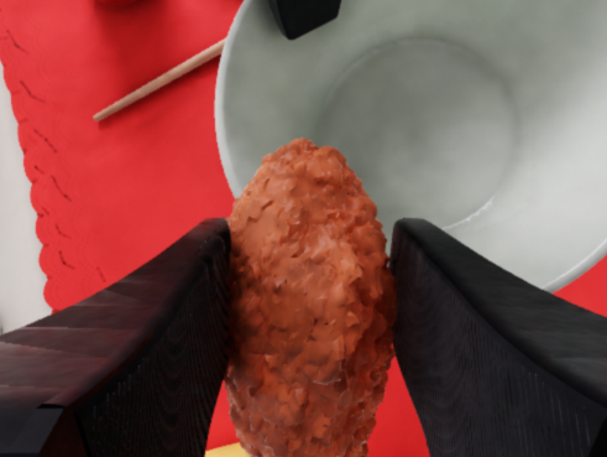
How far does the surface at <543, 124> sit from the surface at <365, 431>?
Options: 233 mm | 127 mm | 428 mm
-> 127 mm
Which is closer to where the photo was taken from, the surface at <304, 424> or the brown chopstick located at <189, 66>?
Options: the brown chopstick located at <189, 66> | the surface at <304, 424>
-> the surface at <304, 424>
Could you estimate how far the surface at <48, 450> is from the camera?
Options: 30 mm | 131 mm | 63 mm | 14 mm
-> 30 mm
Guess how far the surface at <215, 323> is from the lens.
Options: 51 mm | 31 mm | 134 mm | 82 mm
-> 82 mm
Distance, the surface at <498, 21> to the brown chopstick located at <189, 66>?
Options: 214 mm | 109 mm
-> 214 mm
